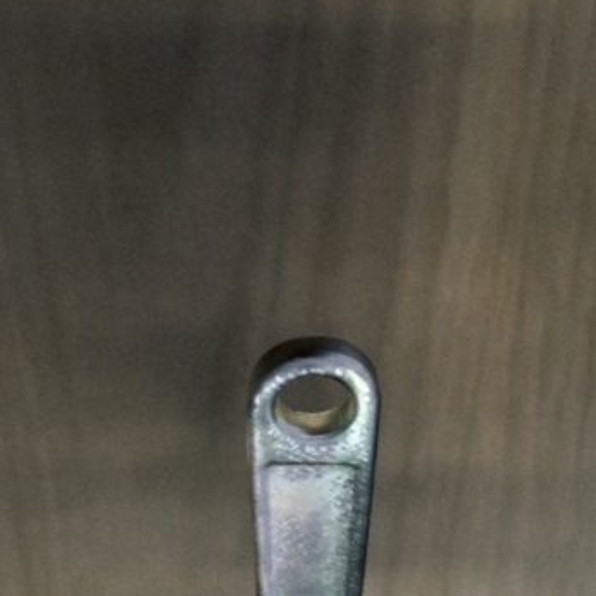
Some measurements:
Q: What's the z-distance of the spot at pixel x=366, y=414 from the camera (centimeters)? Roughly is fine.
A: 14 centimeters from the camera.
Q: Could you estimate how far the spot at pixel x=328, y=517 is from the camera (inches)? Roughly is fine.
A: About 6 inches from the camera.
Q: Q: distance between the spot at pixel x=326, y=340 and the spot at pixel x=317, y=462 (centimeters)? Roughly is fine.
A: Approximately 2 centimeters.
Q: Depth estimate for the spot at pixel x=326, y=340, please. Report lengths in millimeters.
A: I'd say 139 millimeters.
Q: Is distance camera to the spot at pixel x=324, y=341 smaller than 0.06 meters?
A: no
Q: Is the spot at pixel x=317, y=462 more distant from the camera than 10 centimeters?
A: yes
